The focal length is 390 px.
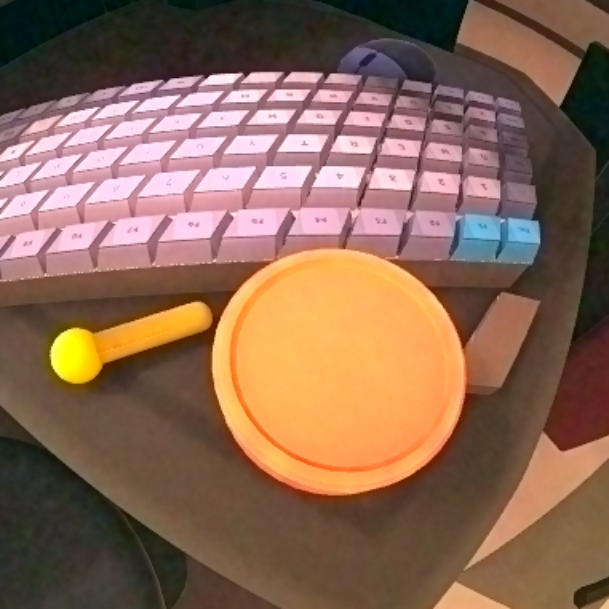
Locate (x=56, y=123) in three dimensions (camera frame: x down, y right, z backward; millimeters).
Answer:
(-87, -109, -142)

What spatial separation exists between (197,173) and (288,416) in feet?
0.311

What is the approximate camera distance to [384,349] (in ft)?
0.225

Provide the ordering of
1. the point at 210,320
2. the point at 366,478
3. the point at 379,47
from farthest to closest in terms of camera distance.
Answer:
the point at 379,47 > the point at 210,320 > the point at 366,478

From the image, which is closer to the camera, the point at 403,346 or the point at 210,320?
the point at 403,346

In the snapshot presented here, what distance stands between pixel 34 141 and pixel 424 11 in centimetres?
29.3

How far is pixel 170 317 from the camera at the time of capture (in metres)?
0.112

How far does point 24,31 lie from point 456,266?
1.012m

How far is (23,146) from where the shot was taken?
0.433ft

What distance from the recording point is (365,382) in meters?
0.065

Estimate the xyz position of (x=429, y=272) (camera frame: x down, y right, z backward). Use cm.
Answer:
(-1.1, 4.3, -13.2)

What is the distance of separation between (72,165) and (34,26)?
0.841 m

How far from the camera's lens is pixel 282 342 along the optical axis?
6.7 centimetres

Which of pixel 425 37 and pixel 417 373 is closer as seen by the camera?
pixel 417 373

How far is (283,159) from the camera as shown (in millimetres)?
135

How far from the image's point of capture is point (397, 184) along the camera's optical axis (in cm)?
13.0

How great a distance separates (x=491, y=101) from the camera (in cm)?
17.7
